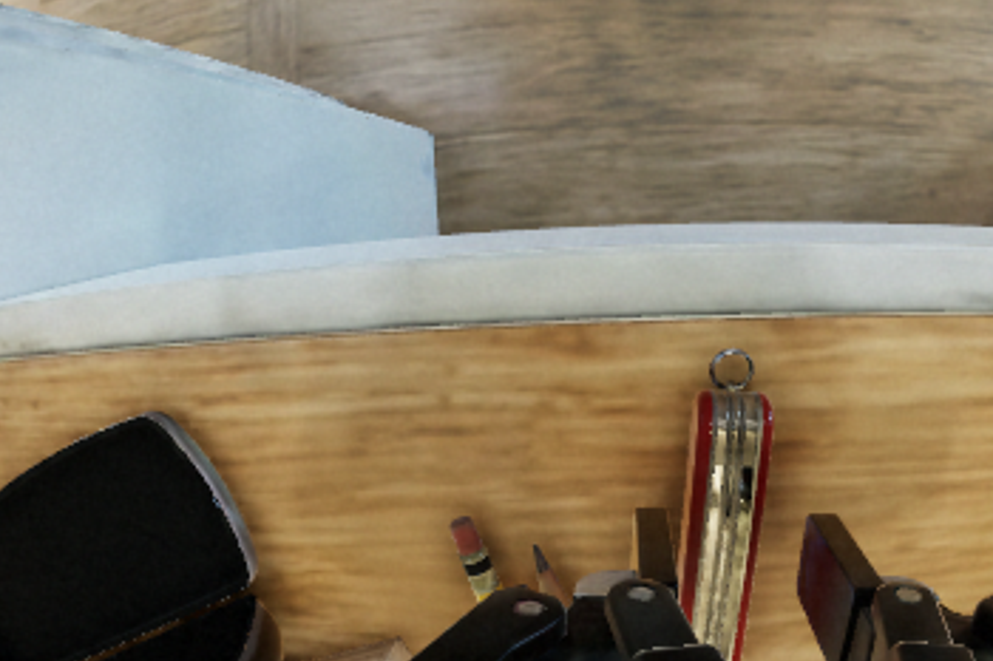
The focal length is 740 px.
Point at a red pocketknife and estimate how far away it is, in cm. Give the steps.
Position in the image: (733, 460)
Edge pixels: (683, 508), (762, 517)
Span in pixels = √((762 − 683)² + (517 − 508)²) = 80 px
Actual span ≈ 1.9 cm
Depth = focal length × actual span / span in pixels = 740 × 1.9 / 80 = 17.6 cm
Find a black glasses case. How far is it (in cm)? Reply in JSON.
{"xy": [18, 582], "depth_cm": 20.3}
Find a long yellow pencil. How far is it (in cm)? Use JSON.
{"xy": [475, 563], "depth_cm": 18.7}
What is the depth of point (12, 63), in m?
0.199
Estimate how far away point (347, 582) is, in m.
0.198
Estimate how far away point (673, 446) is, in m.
0.185
